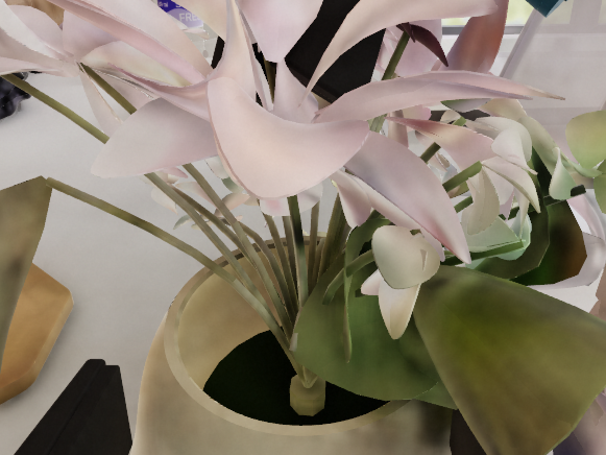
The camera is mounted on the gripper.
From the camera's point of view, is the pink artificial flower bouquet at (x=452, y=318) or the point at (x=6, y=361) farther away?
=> point at (x=6, y=361)
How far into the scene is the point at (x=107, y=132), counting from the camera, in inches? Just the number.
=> 5.9
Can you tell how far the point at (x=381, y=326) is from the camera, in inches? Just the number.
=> 4.7
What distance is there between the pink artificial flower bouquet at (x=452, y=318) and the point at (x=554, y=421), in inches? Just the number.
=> 1.1
